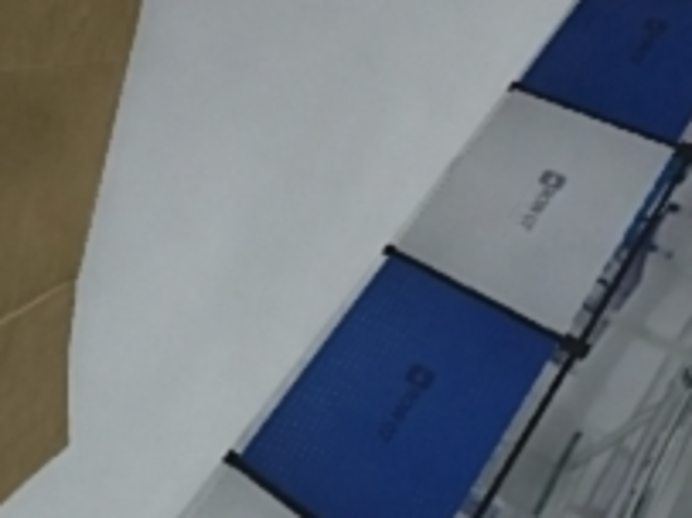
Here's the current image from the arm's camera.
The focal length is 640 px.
> distance from camera to the point at column 127, row 281?
(A) 25.5 cm (B) 36.6 cm
A
> What's the distance from my viewpoint to the point at column 397, row 93?
(A) 46.1 cm (B) 32.6 cm (C) 91.8 cm (D) 65.0 cm
A
> Please tell me the depth of the point at column 18, row 46 as seen from the camera.
(A) 13.5 cm (B) 1.4 cm (C) 6.4 cm (D) 3.0 cm
A
> Estimate the camera's range to the point at column 219, row 325.
(A) 173.7 cm (B) 37.9 cm (C) 81.1 cm (D) 372.0 cm
B
> The point at column 69, row 161 or the point at column 291, row 107: which one is farther away from the camera?
(A) the point at column 291, row 107 (B) the point at column 69, row 161
A
> Length of the straight line joining the point at column 219, row 325 and the point at column 18, row 46?
(A) 53.4 cm (B) 12.7 cm (C) 26.0 cm (D) 109.5 cm
C
> For the log: distance between the point at column 127, row 281 and the point at column 69, row 161?
(A) 8.8 cm (B) 14.6 cm
A
> Between the point at column 322, row 90 and the point at column 291, row 107, what's the distance?
(A) 3.0 cm (B) 2.0 cm
A
